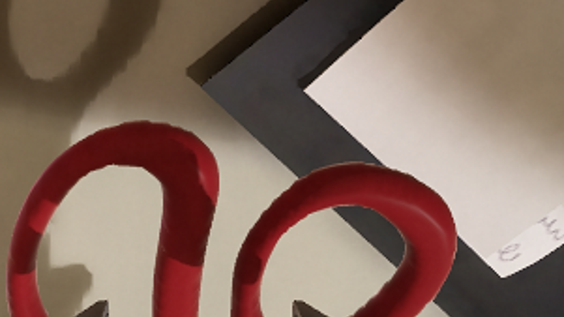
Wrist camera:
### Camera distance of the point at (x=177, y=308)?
20.5 centimetres

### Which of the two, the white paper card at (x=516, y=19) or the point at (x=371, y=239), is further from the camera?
the point at (x=371, y=239)

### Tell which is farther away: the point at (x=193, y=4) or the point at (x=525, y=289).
the point at (x=525, y=289)

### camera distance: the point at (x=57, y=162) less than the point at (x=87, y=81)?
yep

